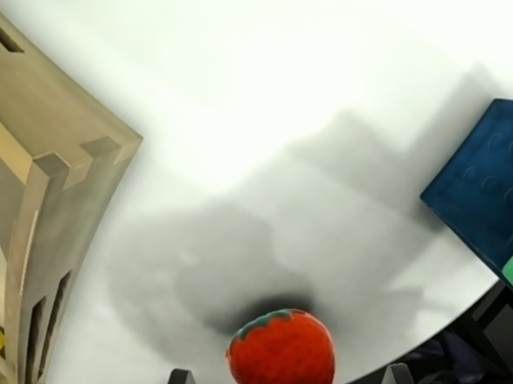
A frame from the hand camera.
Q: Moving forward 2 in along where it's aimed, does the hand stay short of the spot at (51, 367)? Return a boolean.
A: False
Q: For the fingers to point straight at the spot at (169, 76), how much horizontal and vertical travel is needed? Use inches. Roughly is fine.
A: Move the gripper 2 in to the left and 4 in up.
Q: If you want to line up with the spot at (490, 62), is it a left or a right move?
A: Looks like right.
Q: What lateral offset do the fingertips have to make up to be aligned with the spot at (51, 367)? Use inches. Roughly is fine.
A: Maybe 7 in to the left.
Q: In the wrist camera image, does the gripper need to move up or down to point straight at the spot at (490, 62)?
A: Shift up, then it points at the spot at (490, 62).
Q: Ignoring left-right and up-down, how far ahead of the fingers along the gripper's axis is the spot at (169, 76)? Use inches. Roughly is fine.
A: About 1 in, forward only.
